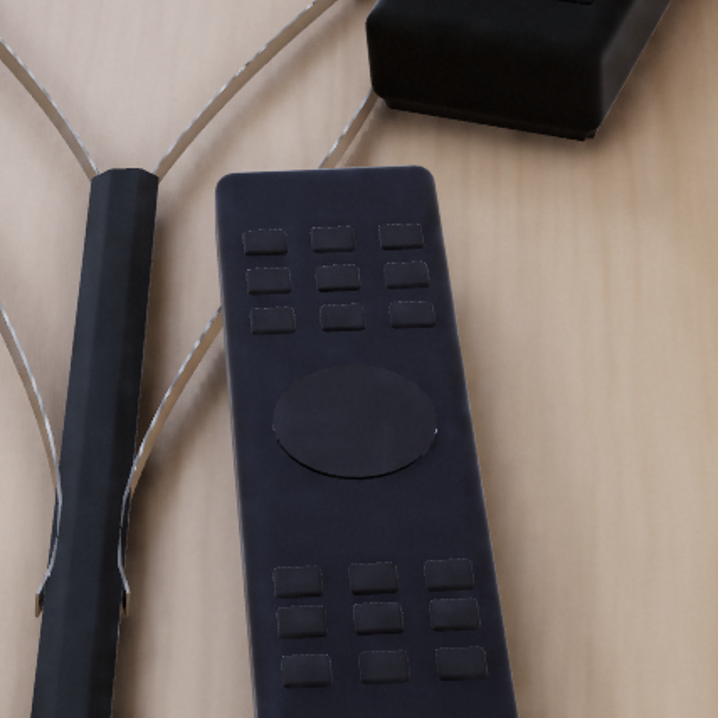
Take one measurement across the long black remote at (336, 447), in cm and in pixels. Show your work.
Physical size ~ 4.5 cm
Endpoints: (234, 456), (474, 436)
Apparent size = sqrt((474 - 234)**2 + (456 - 436)**2) = 241 px
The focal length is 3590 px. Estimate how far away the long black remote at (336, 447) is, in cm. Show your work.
Distance = focal length * physical size / apparent size = 3590 * 4.5 / 241 = 67.0 cm
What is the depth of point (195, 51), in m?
0.820
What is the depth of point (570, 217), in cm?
76.1
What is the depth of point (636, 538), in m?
0.684
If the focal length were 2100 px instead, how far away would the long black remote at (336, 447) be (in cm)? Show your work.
Distance = focal length * physical size / apparent size = 2100 * 4.5 / 241 = 39.2 cm
